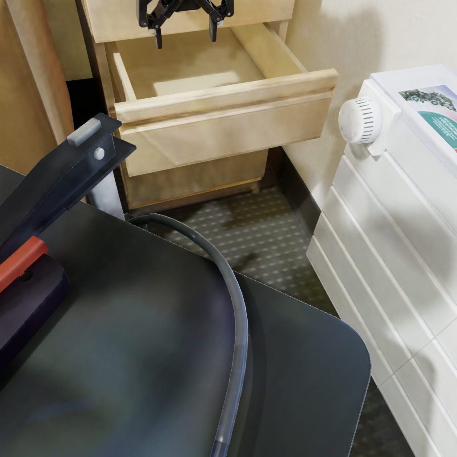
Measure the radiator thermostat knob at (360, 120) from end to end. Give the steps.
Real size ≈ 6.1 cm
Endpoints: (358, 97), (363, 143)
Size in the image = √((363 - 358)² + (143 - 97)²) = 46 px
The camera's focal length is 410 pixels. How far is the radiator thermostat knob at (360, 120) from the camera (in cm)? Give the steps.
Depth = focal length · real size / size in the image = 410 · 6.1 / 46 = 54.4 cm
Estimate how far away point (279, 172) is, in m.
1.258
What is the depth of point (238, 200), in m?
1.226
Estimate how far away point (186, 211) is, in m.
1.187
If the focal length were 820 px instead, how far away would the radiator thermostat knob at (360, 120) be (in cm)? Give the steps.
Depth = focal length · real size / size in the image = 820 · 6.1 / 46 = 108.7 cm
